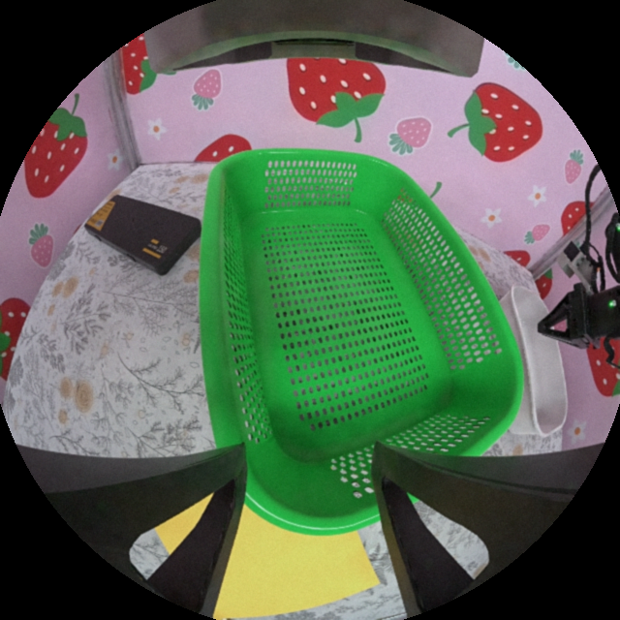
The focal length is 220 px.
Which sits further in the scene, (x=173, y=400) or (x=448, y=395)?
(x=448, y=395)

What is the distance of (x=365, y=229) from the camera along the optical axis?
32.2 cm

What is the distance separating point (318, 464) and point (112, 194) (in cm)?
59.9

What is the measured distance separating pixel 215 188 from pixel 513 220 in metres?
0.64

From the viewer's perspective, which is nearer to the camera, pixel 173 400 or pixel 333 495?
pixel 333 495

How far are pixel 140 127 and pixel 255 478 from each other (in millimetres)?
689

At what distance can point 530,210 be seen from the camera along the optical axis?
31.3 centimetres

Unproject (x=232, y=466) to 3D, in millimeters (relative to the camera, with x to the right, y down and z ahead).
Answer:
(-23, 46, 52)

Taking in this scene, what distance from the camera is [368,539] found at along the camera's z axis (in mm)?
137

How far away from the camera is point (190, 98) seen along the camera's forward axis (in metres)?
0.26

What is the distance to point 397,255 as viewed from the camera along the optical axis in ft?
0.96

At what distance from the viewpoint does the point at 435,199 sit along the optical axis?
0.40m

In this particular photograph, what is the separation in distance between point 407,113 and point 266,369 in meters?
0.46

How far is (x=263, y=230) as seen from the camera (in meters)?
0.29

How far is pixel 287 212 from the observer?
12.04 inches

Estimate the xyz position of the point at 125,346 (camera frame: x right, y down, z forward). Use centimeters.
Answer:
(-21.0, 4.1, 19.0)

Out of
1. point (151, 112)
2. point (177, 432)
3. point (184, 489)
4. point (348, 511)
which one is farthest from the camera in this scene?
point (151, 112)

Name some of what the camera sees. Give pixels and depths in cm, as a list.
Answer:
- black box [152,224]: 24.5 cm
- green plastic basket [476,390]: 17.9 cm
